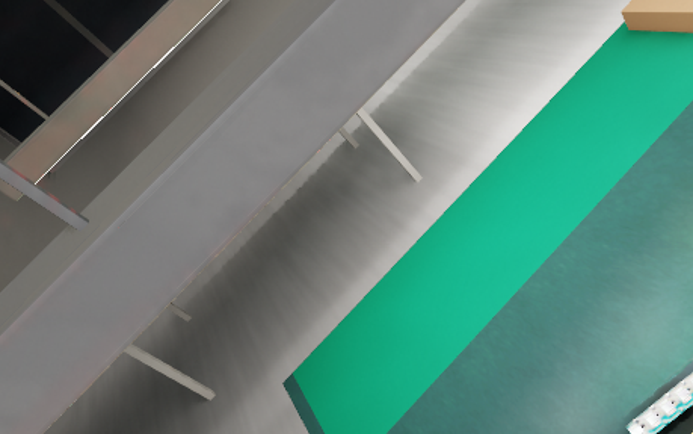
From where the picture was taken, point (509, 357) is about 109.9 cm away.
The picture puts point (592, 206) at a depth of 122.2 cm.
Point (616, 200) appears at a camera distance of 118.2 cm.
